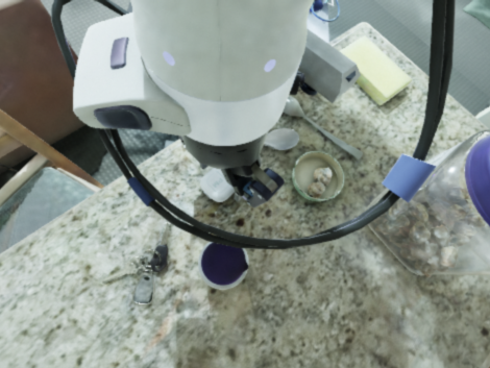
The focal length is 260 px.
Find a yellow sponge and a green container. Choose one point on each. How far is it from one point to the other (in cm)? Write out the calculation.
Yellow sponge: pixel (386, 79), depth ≈ 42.7 cm
Green container: pixel (311, 162), depth ≈ 38.7 cm
Difference across the image ≈ 19.5 cm
Depth difference = 42.7 − 38.7 = 4.0 cm
Straight-line distance = √(difference across the image² + depth difference²) = √(19.5² + 4.0²) = 19.9 cm
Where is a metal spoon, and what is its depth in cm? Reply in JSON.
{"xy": [294, 111], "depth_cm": 40.3}
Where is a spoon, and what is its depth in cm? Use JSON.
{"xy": [287, 137], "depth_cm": 39.1}
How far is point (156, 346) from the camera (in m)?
0.29
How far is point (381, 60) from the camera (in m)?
0.44
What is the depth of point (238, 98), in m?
0.12
